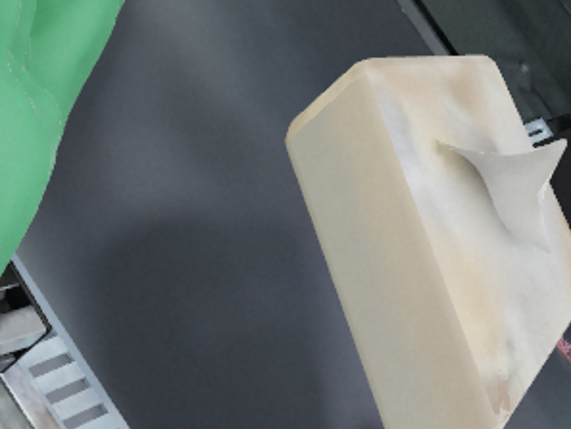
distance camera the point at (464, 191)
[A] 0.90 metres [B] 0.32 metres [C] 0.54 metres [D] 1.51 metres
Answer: [A]
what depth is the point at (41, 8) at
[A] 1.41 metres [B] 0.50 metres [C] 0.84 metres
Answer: [C]
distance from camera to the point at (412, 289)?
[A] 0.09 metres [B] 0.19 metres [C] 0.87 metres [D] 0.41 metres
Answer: [C]
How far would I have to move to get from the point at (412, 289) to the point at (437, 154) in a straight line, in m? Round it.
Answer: 0.06 metres
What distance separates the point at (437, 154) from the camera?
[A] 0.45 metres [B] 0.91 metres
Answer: [B]
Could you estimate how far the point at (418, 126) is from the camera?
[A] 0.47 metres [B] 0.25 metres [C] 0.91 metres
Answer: [C]
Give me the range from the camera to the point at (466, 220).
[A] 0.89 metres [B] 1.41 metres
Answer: [A]
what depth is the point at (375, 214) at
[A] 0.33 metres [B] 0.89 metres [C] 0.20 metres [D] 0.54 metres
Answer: [B]
